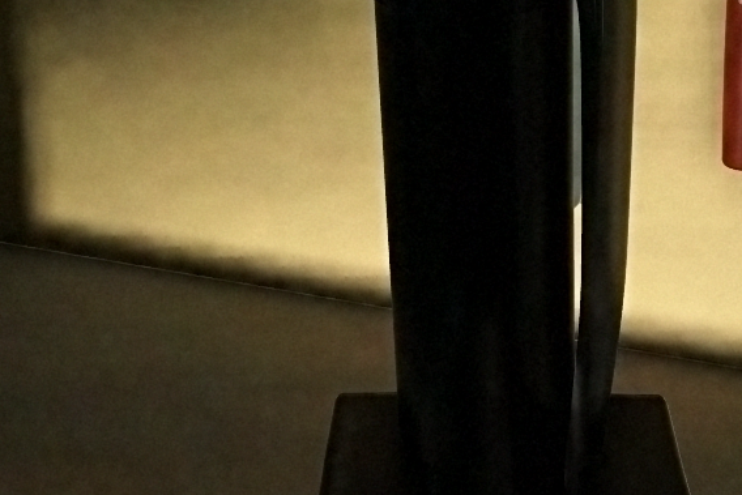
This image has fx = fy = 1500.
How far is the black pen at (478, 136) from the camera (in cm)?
9.0
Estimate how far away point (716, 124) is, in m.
0.30
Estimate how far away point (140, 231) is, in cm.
35.0
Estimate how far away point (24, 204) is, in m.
0.36
